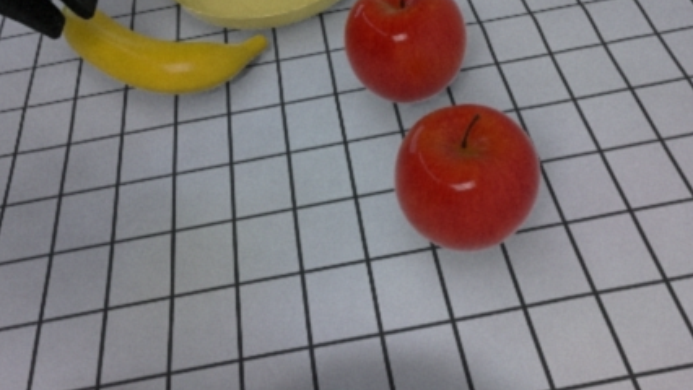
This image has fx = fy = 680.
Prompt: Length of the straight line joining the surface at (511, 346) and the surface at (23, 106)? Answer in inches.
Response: In the real scene, the surface at (511, 346) and the surface at (23, 106) are separated by 15.9 inches, point to point.

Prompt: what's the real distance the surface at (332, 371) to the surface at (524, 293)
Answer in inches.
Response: The surface at (332, 371) and the surface at (524, 293) sit about 4.5 inches from each other.

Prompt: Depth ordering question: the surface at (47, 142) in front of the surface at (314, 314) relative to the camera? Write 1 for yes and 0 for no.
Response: 0

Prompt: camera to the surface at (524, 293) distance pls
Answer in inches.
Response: From where the picture was taken, the surface at (524, 293) is about 14.9 inches away.

